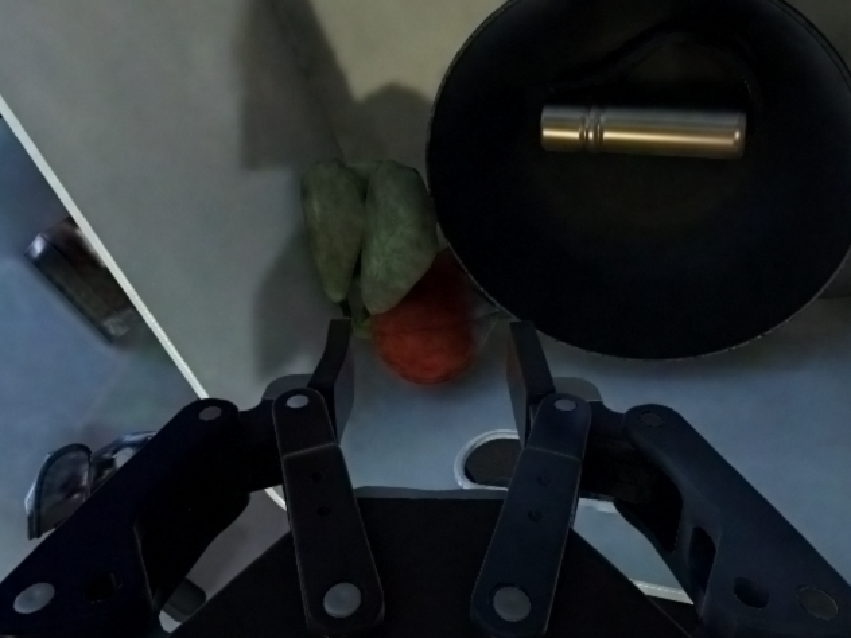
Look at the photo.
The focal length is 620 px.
how far is the small torch at x=595, y=135 in front of gripper along the direction its pointing
Use inches. Leave out the unit. -> 4.6
Vertical misalignment, gripper frame, to the small torch at x=595, y=135: how much and which way in inches? Leave out the unit. Positive means down. -> -1.6
Which way, and how far, should the hand shift sideways to be centered on the small torch at x=595, y=135 in inches? Leave out the unit. Positive means right. -> 2.9
